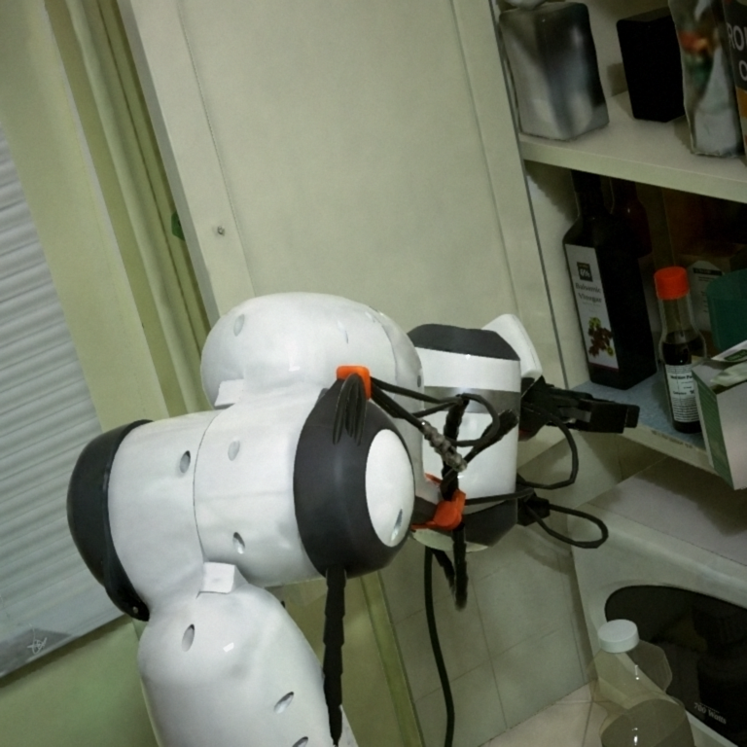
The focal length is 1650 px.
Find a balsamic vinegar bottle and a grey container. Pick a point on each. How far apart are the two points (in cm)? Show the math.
Balsamic vinegar bottle: pixel (627, 357), depth ~ 180.0 cm
Grey container: pixel (564, 88), depth ~ 164.6 cm
Difference across the image ~ 28.1 cm
Depth difference = 180.0 - 164.6 = 15.4 cm
Distance = sqrt(difference across the image**2 + depth difference**2) = sqrt(28.1**2 + 15.4**2) = 32.0 cm
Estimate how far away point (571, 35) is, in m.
1.634
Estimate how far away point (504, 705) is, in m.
1.903
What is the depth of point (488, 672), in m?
1.880
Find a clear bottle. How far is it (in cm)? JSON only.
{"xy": [634, 674], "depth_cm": 164.7}
